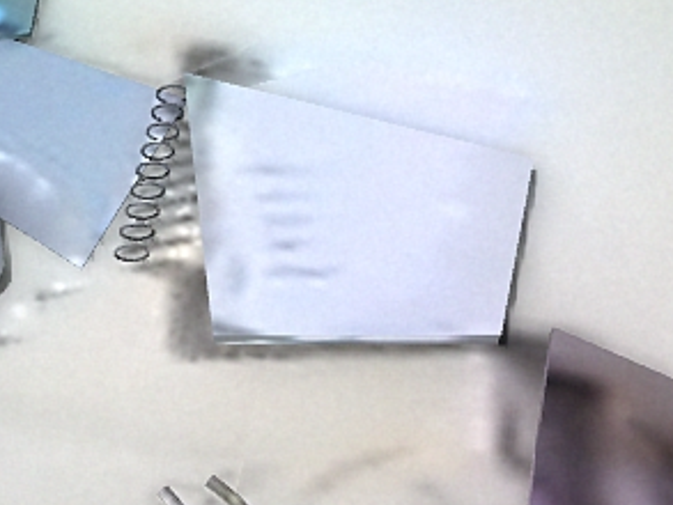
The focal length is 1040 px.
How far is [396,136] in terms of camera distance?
1.807 ft

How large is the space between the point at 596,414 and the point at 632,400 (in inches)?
0.79

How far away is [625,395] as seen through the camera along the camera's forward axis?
19.35 inches

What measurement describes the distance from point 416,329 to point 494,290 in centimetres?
4.5

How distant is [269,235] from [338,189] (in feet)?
0.143

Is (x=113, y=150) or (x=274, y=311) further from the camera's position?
(x=113, y=150)

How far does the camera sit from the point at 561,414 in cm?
48.8

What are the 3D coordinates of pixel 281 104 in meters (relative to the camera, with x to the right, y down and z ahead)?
(-0.029, -0.079, 0.559)

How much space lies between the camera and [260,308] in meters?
0.507

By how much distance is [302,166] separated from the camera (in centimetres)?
54.2

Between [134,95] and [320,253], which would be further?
[134,95]

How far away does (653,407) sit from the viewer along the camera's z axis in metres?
0.489

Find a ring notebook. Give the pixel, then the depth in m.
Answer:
(377,272), 0.516 m

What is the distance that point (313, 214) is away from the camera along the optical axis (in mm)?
530

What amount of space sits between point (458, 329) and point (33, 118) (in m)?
0.252

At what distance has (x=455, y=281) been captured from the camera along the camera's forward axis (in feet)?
1.687

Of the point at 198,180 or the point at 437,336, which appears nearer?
the point at 437,336

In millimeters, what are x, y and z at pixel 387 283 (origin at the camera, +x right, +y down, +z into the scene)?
(25, 15, 513)
